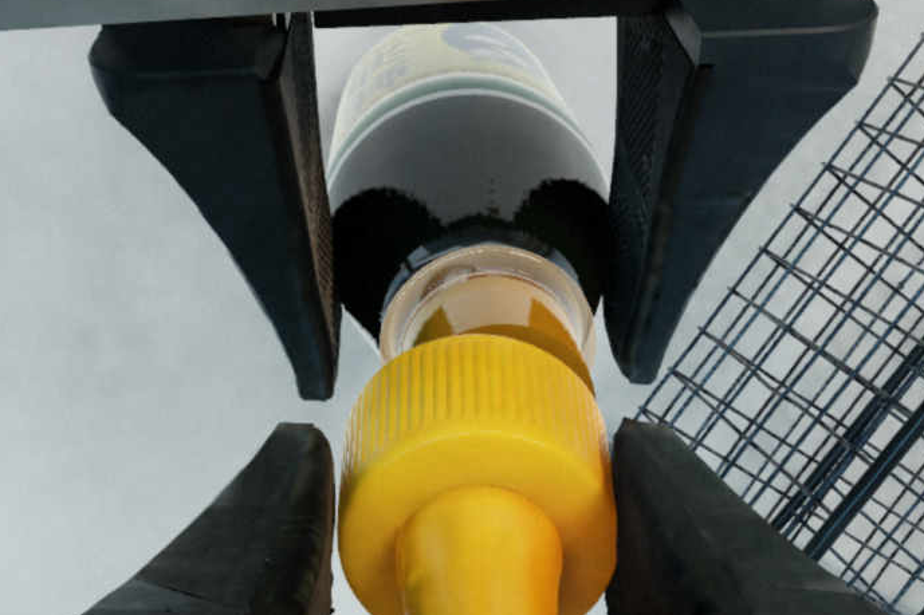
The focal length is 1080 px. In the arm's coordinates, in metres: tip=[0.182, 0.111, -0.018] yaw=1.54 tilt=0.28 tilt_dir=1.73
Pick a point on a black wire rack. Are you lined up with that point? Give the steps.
Black wire rack: at (853, 497)
Spot straight below the gripper: (429, 411)
Error right in the image ≈ 0.092 m
Error up in the image ≈ -0.047 m
Image right, in the arm's axes = (cos(yaw), sin(yaw)) = (cos(1.54), sin(1.54)) = (0.031, 1.000)
Image up, in the arm's axes = (-sin(yaw), cos(yaw)) = (-1.000, 0.031)
Move = error right * image right + error up * image up = 0.092 * (0.031, 1.000) + (-0.047) * (-1.000, 0.031) = (0.050, 0.091) m
Goal = tip + move = (0.182, 0.111) + (0.050, 0.091) = (0.232, 0.202) m
Length of the move = sqrt(0.050^2 + 0.091^2) = 0.104 m
Lined up (within 0.02 m)? 0.104 >= 0.02, so no
